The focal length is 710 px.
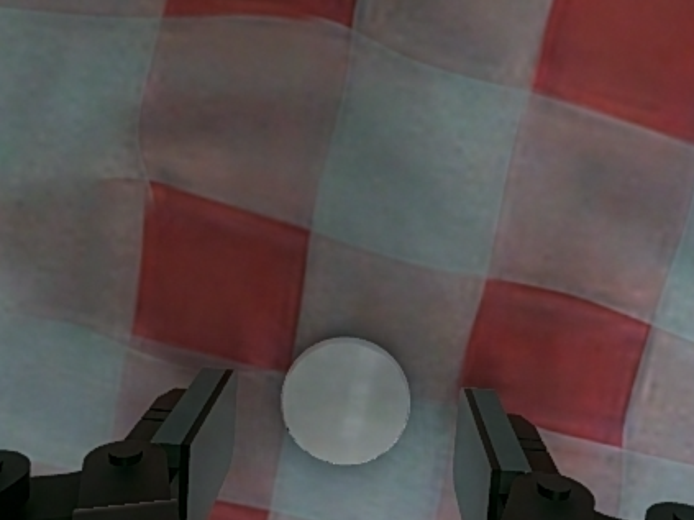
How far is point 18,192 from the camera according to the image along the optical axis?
164mm

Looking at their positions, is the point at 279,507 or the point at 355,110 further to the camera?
the point at 279,507

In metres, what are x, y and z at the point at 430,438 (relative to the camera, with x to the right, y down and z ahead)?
(0.020, 0.042, 0.172)

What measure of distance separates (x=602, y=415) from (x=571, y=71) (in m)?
0.080

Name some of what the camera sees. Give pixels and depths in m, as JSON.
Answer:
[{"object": "white round disc", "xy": [337, 425], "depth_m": 0.164}]

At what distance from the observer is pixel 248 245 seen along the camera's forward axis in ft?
0.539

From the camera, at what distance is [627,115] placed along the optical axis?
0.154 metres

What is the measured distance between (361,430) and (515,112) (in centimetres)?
8.0

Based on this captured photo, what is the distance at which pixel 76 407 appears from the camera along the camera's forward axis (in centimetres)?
17.4

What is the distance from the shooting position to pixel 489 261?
16.3 centimetres

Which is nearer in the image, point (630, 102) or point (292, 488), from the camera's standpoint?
point (630, 102)

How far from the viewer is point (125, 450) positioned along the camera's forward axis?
4.35 inches

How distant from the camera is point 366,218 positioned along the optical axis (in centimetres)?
16.2

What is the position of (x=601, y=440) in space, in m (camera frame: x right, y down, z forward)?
(0.060, 0.042, 0.171)

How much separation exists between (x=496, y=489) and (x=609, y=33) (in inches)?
3.89

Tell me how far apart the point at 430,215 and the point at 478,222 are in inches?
0.43

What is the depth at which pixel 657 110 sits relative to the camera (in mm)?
154
